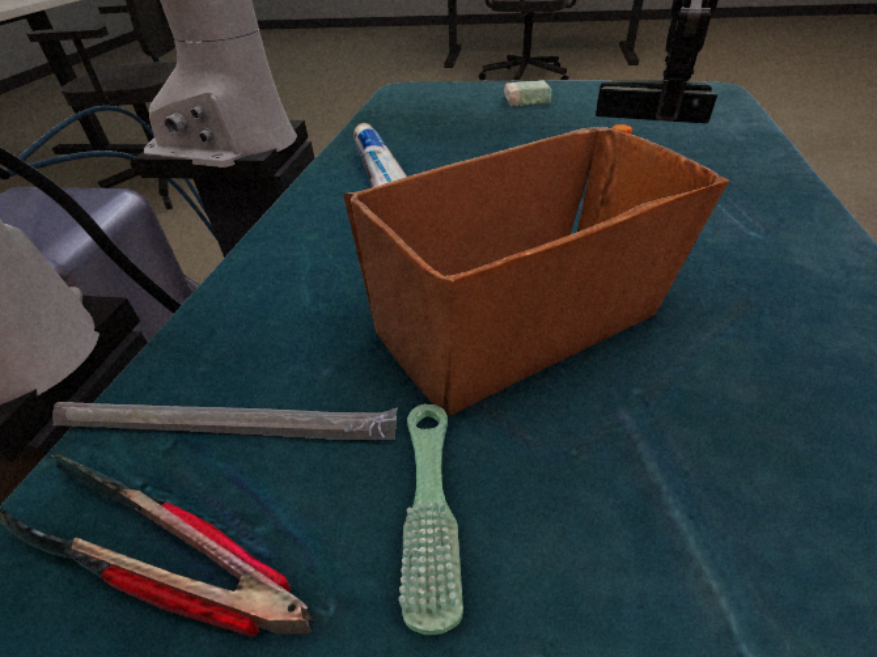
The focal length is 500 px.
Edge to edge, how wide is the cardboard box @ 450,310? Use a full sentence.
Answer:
The physical width of the cardboard box @ 450,310 comes out to 18.0 centimetres.
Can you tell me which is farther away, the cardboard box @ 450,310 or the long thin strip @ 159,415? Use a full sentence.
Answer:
Of the cardboard box @ 450,310 and the long thin strip @ 159,415, the one sitting further away is the long thin strip.
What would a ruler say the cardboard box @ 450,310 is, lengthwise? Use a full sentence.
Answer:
At its longest, the cardboard box @ 450,310 measures roughly 27.0 centimetres.
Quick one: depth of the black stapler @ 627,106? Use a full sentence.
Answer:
The black stapler @ 627,106 has a depth from the camera of 54.5 centimetres.
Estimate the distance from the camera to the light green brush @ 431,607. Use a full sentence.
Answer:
The scene depth at the light green brush @ 431,607 is 26.6 centimetres.
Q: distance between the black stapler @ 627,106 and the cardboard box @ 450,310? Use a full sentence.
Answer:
The cardboard box @ 450,310 lies at a distance from the black stapler @ 627,106 of about 41.2 centimetres.
